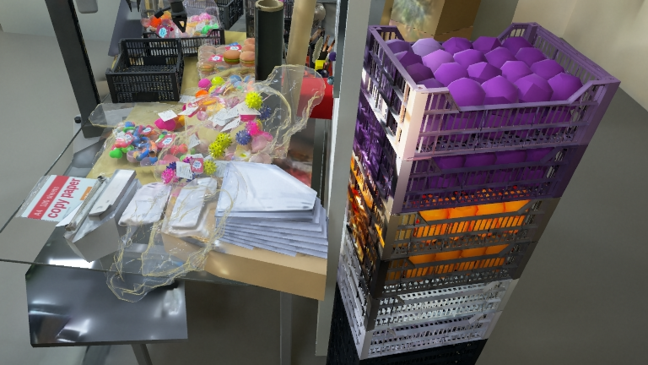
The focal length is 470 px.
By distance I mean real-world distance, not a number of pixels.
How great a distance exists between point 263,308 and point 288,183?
0.988 meters

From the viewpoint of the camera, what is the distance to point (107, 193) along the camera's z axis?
4.617 ft

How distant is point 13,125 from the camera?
315.9 centimetres

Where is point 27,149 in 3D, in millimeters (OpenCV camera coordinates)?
(-1888, -207, 2963)

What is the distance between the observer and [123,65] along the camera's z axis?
2.193 m

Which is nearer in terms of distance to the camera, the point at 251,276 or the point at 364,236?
the point at 364,236

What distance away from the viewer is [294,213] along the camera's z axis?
129.0cm

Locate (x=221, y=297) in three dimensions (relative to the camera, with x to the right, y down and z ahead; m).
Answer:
(-0.484, 0.543, 2.196)

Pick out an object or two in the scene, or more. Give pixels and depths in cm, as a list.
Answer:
- plastic packaging (191,217): 112.6 cm
- black crate (189,54): 235.4 cm

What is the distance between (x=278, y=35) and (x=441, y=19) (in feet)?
6.126

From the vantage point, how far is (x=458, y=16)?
10.563 feet

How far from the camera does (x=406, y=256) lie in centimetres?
103.9

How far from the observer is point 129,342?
1.335 metres

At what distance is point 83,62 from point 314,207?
6.175ft

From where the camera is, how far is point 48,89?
3.550m

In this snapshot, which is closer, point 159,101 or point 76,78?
point 159,101

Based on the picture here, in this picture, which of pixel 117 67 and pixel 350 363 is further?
pixel 117 67

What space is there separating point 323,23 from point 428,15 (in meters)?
1.225
